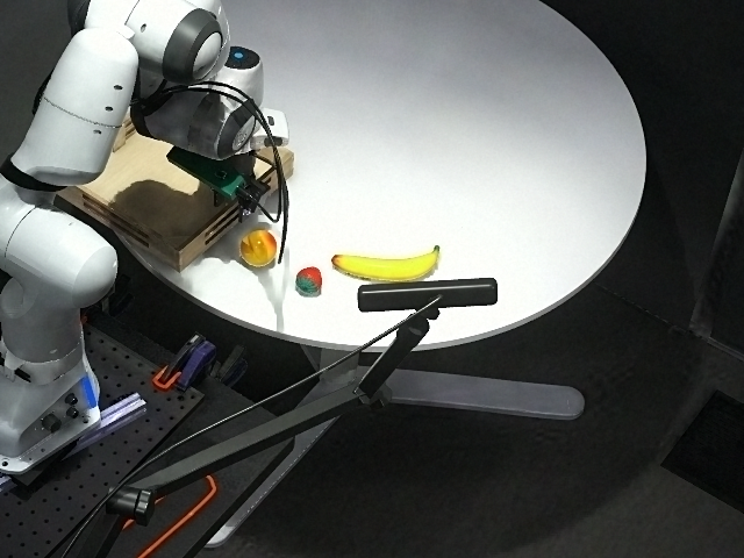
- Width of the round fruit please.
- about 0.2 feet
